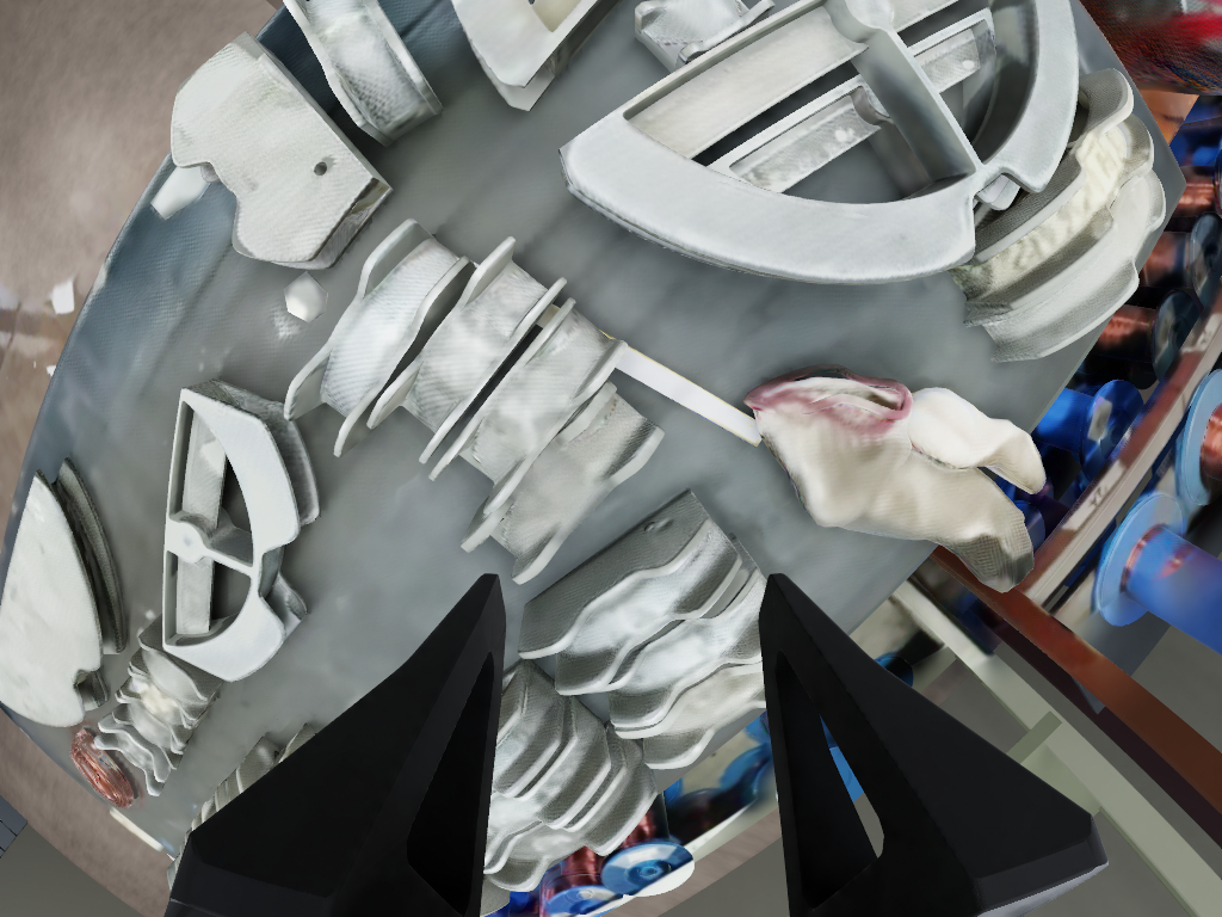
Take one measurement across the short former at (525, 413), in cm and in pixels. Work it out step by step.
Actual size ≈ 7.8 cm
Edge pixels: (479, 470), (596, 327)
Apparent size = √((596 − 479)² + (470 − 327)²) = 185 px
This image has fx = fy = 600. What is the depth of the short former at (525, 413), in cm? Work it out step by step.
Depth = focal length × actual size ÷ apparent size = 600 × 7.8 ÷ 185 = 25.3 cm
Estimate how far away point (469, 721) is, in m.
0.098
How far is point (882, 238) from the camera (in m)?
0.193
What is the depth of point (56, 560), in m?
0.240
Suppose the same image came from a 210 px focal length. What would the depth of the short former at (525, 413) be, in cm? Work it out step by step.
Depth = focal length × actual size ÷ apparent size = 210 × 7.8 ÷ 185 = 8.9 cm
